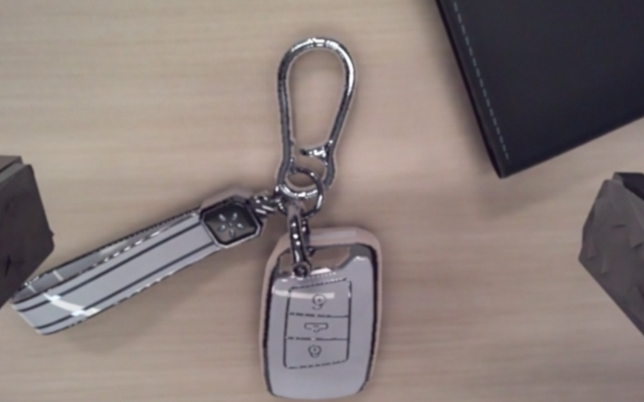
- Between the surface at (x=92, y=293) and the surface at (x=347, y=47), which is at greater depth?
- The surface at (x=92, y=293).
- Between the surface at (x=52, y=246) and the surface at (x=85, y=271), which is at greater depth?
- The surface at (x=85, y=271).
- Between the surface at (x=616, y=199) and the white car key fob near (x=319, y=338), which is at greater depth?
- The white car key fob near (x=319, y=338).
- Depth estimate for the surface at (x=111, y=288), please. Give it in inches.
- 5.9 inches.
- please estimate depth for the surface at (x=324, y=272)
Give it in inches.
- 5.8 inches.
